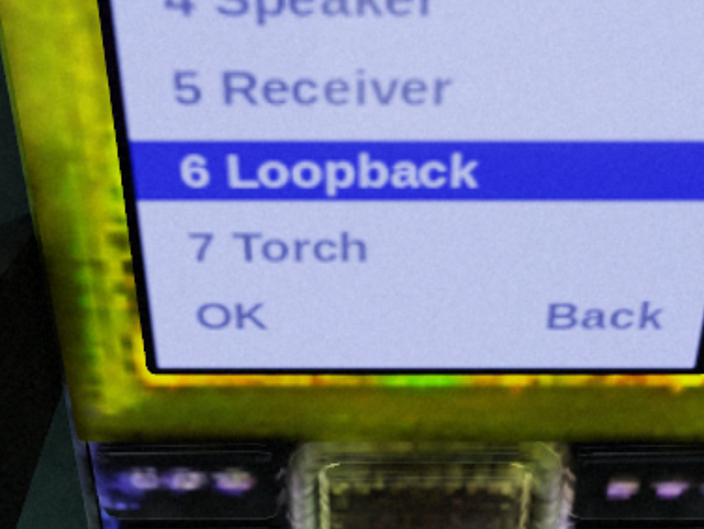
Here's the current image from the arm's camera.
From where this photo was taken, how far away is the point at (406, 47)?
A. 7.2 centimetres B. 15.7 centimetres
A.
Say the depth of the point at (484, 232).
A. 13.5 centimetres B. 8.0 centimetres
B.
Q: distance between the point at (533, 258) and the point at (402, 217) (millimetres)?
10 millimetres
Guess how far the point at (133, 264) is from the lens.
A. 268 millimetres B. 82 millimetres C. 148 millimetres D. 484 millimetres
B.
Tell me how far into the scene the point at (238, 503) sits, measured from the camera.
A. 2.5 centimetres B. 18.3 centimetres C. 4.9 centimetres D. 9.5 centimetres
D.
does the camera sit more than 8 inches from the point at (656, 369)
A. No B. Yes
A.
